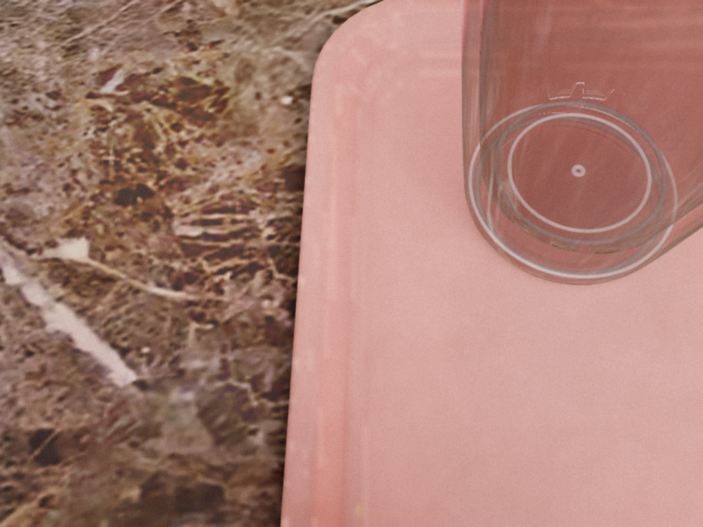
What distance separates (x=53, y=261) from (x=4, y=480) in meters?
0.05

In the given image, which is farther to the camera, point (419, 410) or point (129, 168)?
point (129, 168)

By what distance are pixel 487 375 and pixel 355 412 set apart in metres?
0.03

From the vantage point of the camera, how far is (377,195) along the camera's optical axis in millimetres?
169

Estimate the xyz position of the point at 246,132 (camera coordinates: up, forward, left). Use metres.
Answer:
(0.037, 0.184, 0.030)

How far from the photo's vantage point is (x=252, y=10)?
203mm

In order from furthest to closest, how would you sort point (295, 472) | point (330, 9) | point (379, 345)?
point (330, 9), point (379, 345), point (295, 472)

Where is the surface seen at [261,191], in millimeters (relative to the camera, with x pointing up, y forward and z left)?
(19, 175, 24)

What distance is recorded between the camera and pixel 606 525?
134 mm

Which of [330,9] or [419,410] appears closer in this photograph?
[419,410]

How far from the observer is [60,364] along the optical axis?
157 mm

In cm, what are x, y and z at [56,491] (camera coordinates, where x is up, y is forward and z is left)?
(-5.1, 14.5, 6.6)

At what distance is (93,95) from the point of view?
0.629 ft

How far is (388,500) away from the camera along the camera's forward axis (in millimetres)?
138

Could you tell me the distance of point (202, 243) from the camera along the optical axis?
0.17 meters

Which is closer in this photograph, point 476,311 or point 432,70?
point 476,311

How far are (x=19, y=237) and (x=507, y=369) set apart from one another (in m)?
0.13

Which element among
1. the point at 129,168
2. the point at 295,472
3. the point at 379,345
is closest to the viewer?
the point at 295,472

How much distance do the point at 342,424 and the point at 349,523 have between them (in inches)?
0.80

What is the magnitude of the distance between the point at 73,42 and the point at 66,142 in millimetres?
37

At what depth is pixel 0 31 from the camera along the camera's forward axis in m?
0.20

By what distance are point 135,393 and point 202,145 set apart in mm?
71

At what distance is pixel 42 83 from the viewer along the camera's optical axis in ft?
0.64
